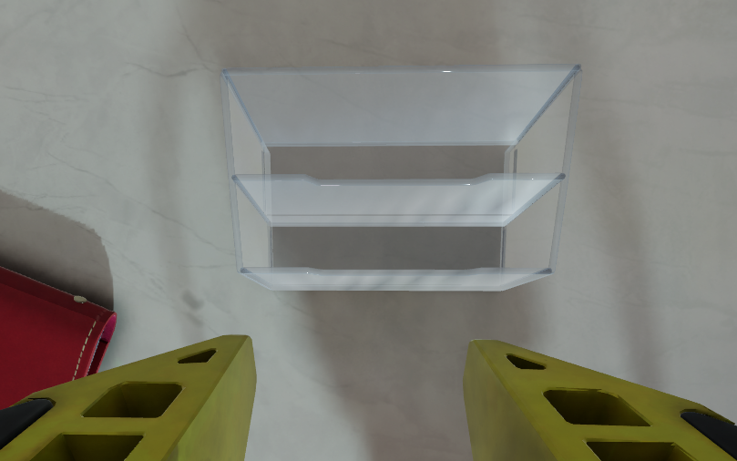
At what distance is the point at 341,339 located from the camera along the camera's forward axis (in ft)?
0.699

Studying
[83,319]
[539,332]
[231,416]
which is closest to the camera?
[231,416]

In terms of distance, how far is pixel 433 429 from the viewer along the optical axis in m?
0.219

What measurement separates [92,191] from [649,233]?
0.240m

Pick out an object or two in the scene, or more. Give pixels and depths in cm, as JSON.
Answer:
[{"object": "clear plastic stand", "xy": [406, 170], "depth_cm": 18.9}]

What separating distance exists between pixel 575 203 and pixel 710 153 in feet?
0.189

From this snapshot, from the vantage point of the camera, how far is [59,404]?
62mm

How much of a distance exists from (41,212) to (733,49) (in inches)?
11.70

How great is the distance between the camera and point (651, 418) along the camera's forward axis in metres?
0.063

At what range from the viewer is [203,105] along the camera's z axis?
0.200m

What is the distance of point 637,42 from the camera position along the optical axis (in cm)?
20.1

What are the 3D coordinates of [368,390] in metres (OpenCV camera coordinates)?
(0.000, 0.073, 0.216)

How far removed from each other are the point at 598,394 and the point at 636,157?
0.165 meters

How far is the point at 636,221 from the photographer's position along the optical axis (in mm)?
209

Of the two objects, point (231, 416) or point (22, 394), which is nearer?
point (231, 416)

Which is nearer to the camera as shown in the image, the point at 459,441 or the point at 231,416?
the point at 231,416

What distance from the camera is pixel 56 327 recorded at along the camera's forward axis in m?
0.191

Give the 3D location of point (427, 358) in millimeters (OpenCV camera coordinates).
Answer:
(26, 57, 215)
